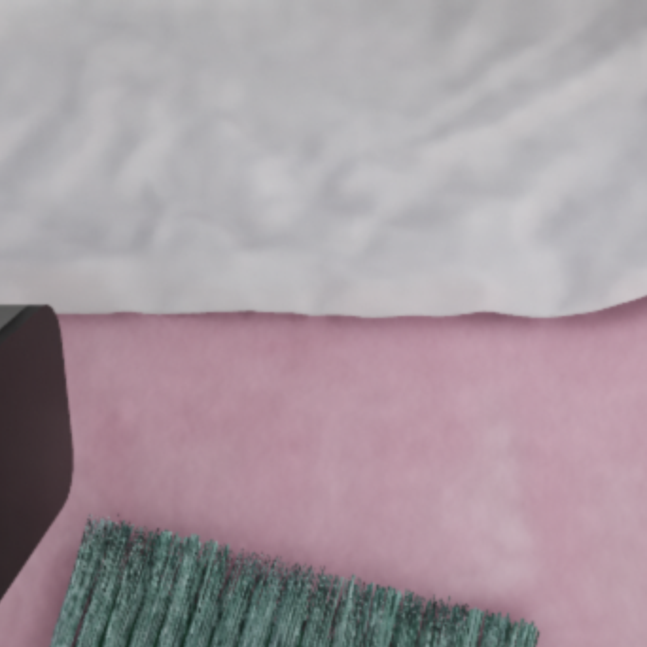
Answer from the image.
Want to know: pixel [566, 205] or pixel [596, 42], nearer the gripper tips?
Pixel [566, 205].
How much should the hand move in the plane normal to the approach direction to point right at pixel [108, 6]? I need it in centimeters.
10.2 centimeters left and 2.4 centimeters up.
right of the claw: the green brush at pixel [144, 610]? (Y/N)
N.
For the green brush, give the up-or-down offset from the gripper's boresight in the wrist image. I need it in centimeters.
11.4 centimeters down.
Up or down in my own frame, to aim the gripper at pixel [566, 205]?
Down.
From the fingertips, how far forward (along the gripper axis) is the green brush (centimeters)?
14.6 centimeters.
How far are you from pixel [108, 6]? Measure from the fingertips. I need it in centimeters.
30.8 centimeters.
